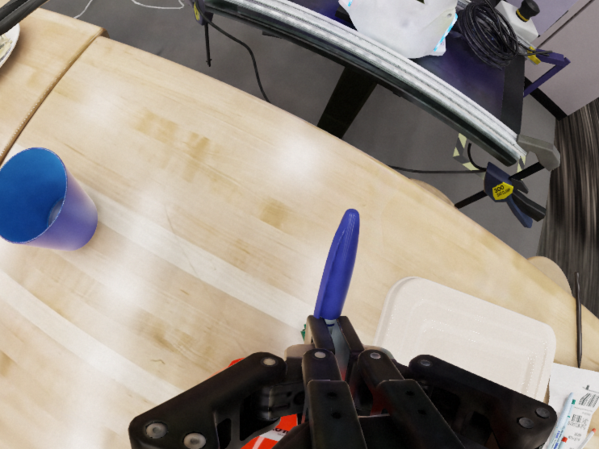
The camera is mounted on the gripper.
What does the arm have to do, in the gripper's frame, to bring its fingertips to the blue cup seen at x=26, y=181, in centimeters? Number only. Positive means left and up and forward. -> [25.2, 7.8, 12.2]
